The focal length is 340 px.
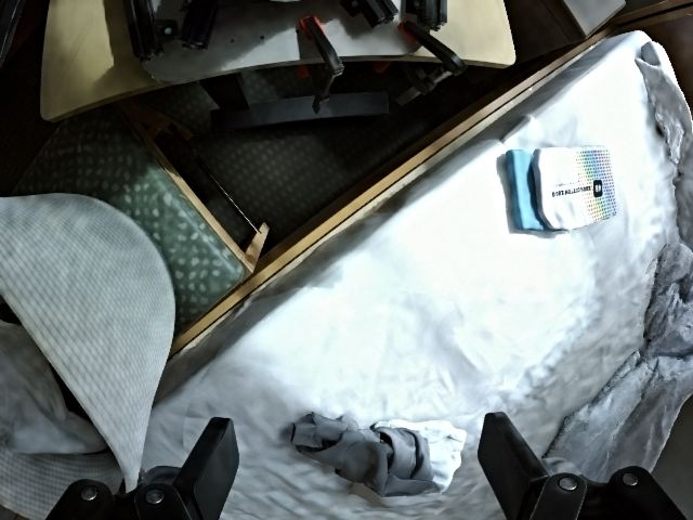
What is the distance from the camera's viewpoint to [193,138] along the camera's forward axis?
1037 millimetres

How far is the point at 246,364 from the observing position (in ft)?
1.844

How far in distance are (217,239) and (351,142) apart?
2.468 feet

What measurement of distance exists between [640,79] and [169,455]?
1.467 metres

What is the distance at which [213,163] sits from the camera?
42.15 inches

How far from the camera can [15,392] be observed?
0.244 metres

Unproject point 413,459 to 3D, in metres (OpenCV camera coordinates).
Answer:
(0.134, 0.403, 0.591)

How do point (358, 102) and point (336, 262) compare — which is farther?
point (358, 102)

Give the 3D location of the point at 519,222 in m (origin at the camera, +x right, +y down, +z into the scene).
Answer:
(0.326, -0.071, 0.578)

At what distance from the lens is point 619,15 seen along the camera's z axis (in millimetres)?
719

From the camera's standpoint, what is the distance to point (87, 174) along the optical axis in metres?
0.448

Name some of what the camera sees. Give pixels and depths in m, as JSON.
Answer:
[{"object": "gray clothes", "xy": [400, 460], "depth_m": 0.581}, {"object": "crumpled white bedding", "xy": [667, 92], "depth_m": 0.524}]

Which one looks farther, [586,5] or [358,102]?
[358,102]

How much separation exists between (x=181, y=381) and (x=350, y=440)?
341 mm

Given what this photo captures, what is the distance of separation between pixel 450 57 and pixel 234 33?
0.270 meters

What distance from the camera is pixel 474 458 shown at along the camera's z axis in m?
0.729

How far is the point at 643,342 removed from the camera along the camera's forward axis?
789 millimetres

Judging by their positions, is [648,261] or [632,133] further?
[648,261]
